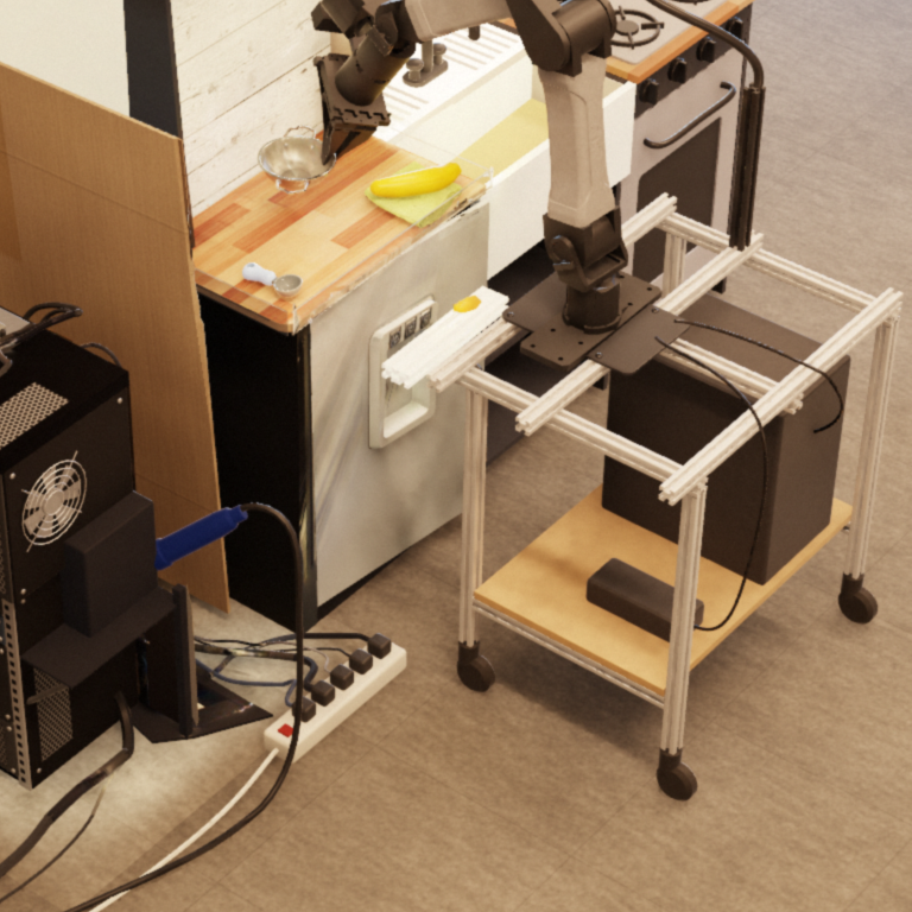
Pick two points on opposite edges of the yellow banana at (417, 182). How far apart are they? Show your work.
Physical span ~ 11.5 cm
Endpoints: (373, 193), (460, 172)
Span in the image = sqrt((460 - 373)**2 + (193 - 172)**2) = 89 px
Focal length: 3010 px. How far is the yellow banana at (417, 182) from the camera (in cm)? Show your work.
Distance from the camera = focal length * physical span / span in the image = 3010 * 11.5 / 89 = 388.9 cm
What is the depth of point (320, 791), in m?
3.697
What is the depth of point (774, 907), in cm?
353.9
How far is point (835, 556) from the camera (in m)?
4.029
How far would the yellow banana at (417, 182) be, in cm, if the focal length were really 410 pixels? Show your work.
Distance from the camera = focal length * physical span / span in the image = 410 * 11.5 / 89 = 53.0 cm
